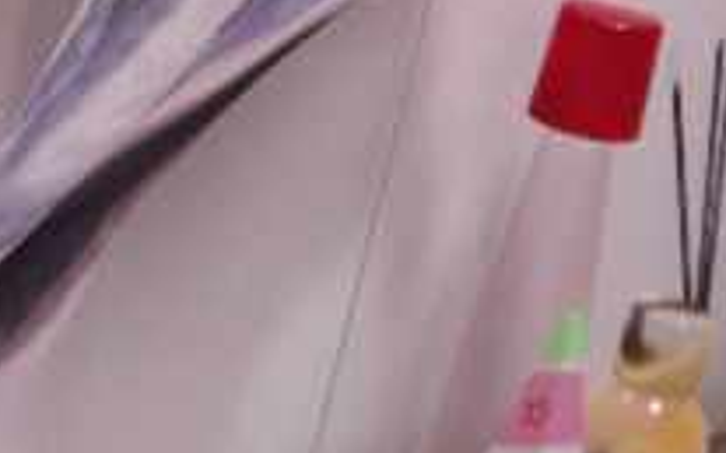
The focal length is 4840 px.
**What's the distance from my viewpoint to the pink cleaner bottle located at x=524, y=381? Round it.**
1.6 metres

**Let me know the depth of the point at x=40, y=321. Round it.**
1.4 metres

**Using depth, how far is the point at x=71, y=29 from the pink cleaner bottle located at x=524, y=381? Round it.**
0.3 metres

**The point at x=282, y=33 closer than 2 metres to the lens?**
yep

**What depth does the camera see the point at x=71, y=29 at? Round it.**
1.4 metres

